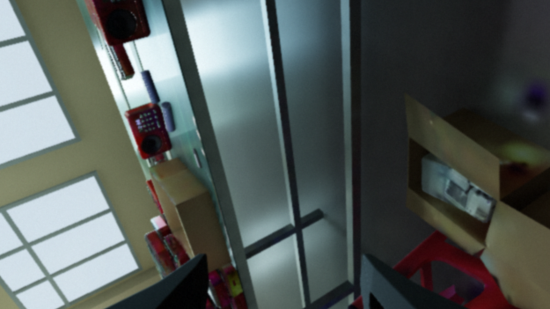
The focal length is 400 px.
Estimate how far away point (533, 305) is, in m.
0.882
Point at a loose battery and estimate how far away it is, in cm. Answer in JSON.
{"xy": [150, 85], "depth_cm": 79.5}
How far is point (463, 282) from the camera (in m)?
1.385
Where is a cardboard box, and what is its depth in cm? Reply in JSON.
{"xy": [182, 200], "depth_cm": 74.1}
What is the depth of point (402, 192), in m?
1.476
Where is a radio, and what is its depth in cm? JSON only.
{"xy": [121, 17], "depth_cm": 62.2}
